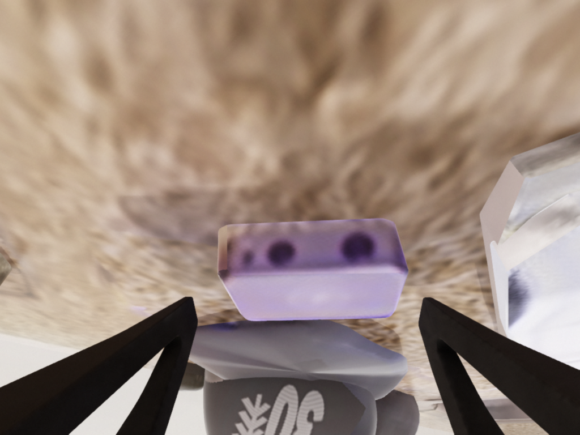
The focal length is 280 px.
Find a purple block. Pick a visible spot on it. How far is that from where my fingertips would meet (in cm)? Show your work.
Where the fingertips would meet: pixel (305, 309), depth ~ 11.1 cm
Purple block: pixel (325, 282), depth ~ 10.4 cm
Forward = object depth - fingertip depth = 10.4 - 11.1 = -0.7 cm
Right of the fingertips ~ 0.7 cm
Down from the fingertips ~ -1.3 cm
Total distance = sqrt(forward**2 + right**2 + down**2) = sqrt((-0.7)**2 + 0.7**2 + (-1.3)**2) = 1.6 cm
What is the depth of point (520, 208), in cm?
8.7
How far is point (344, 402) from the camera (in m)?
0.24
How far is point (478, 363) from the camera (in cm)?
7.4
